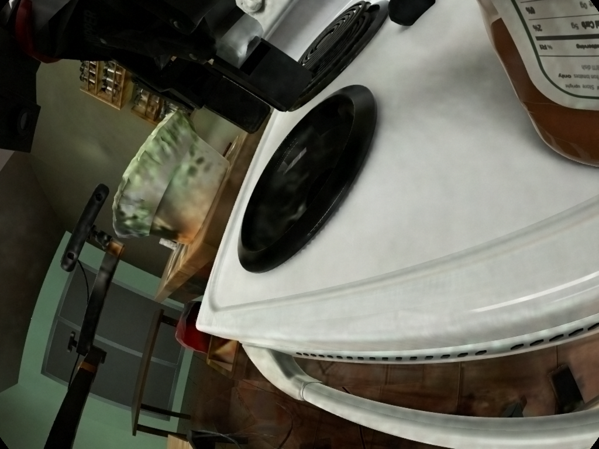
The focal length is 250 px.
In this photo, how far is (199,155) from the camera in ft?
1.89

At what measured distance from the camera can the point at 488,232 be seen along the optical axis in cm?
6.3

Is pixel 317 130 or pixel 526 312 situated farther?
pixel 317 130

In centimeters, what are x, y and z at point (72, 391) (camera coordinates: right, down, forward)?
(-31.5, 23.2, 19.2)

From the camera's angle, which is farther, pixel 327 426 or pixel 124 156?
pixel 124 156

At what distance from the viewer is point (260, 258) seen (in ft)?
0.59

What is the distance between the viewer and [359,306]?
0.279 feet

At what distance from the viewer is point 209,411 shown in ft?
4.41

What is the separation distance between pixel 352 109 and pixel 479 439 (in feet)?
0.78

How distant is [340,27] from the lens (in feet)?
0.93

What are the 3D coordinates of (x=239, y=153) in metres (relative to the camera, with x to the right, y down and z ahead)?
(-0.159, -0.188, 0.641)

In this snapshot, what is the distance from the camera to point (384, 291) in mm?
79

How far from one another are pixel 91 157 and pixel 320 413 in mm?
1898

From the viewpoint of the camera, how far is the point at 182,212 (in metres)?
0.53

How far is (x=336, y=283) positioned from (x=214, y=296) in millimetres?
186

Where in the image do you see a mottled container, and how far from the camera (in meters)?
(163,165), 0.491 meters

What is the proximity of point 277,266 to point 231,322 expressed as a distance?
0.190 feet

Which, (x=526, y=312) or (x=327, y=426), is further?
(x=327, y=426)
